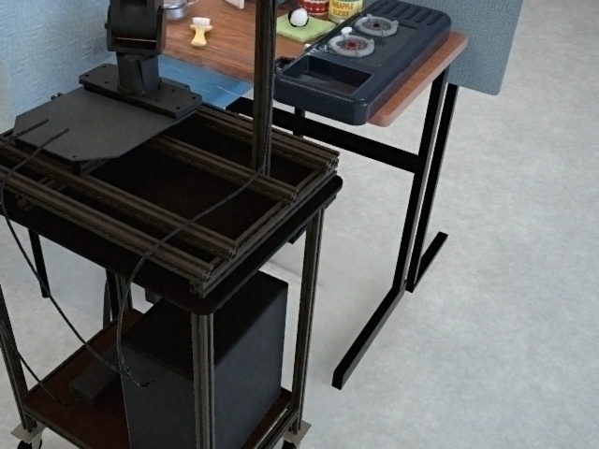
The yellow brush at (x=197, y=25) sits 1.4 meters from the camera.
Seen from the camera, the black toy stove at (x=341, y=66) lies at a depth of 1.2 meters.
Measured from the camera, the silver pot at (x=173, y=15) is 1.4 meters away.
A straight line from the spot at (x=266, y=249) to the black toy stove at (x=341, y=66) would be 0.4 meters long.
